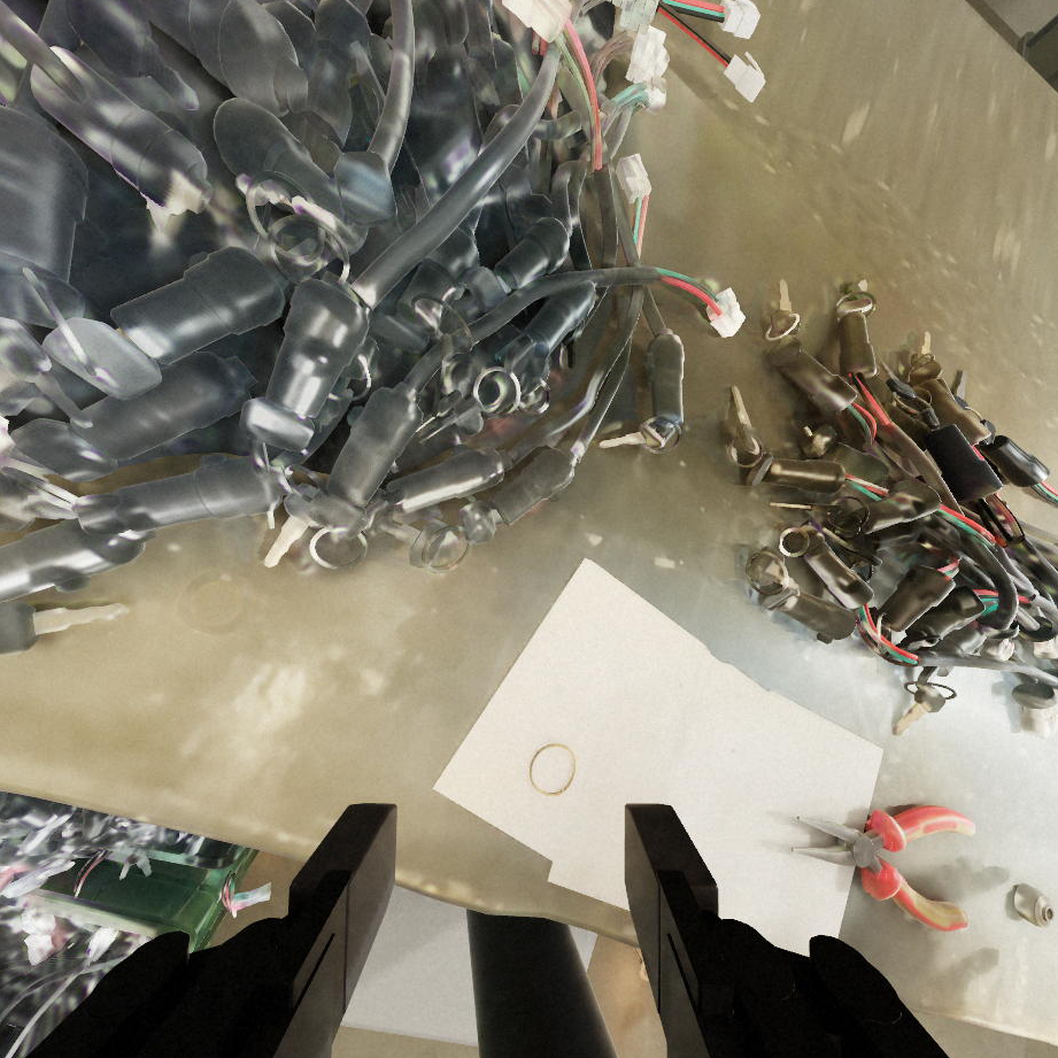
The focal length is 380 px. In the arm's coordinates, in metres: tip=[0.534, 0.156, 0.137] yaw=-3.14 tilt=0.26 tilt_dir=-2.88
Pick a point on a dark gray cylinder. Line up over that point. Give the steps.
Dark gray cylinder: pixel (369, 466)
Spot straight below the gripper: (461, 666)
Error right in the picture ≈ -0.044 m
Error up in the picture ≈ 0.096 m
Picture right, in the arm's axes = (cos(yaw), sin(yaw)) = (cos(-3.14), sin(-3.14)) = (-1.000, -0.002)
Picture up, in the arm's axes = (-sin(yaw), cos(yaw)) = (0.002, -1.000)
Move = error right × picture right + error up × picture up = -0.044 × (-1.000, -0.002) + 0.096 × (0.002, -1.000) = (0.044, -0.096) m
Goal = tip + move = (0.534, 0.156) + (0.044, -0.096) = (0.578, 0.060) m
Distance to move = √(0.044² + (-0.096)²) = 0.106 m
Already lined up (within 0.02 m)? 0.106 ≥ 0.02, so no
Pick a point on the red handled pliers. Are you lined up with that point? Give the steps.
Red handled pliers: pixel (894, 835)
Spot straight below the gripper: (461, 666)
Error right in the picture ≈ 0.276 m
Error up in the picture ≈ -0.116 m
Picture right, in the arm's axes = (cos(yaw), sin(yaw)) = (cos(-3.14), sin(-3.14)) = (-1.000, -0.002)
Picture up, in the arm's axes = (-sin(yaw), cos(yaw)) = (0.002, -1.000)
Move = error right × picture right + error up × picture up = 0.276 × (-1.000, -0.002) + (-0.116) × (0.002, -1.000) = (-0.276, 0.115) m
Goal = tip + move = (0.534, 0.156) + (-0.276, 0.115) = (0.258, 0.271) m
Distance to move = √((-0.276)² + 0.115²) = 0.299 m
Lined up (within 0.02 m)? 0.299 ≥ 0.02, so no
